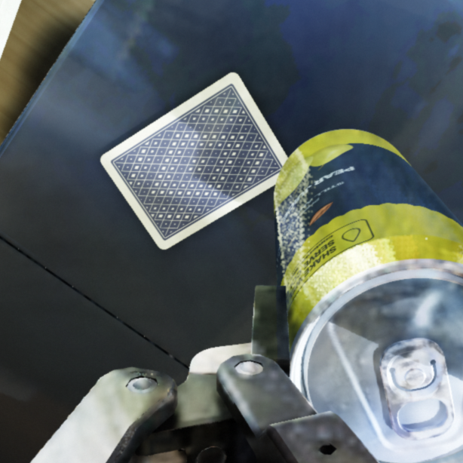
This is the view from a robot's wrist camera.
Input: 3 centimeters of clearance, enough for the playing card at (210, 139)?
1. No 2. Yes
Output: 1
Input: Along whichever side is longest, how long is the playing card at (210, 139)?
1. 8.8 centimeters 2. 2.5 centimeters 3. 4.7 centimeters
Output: 1
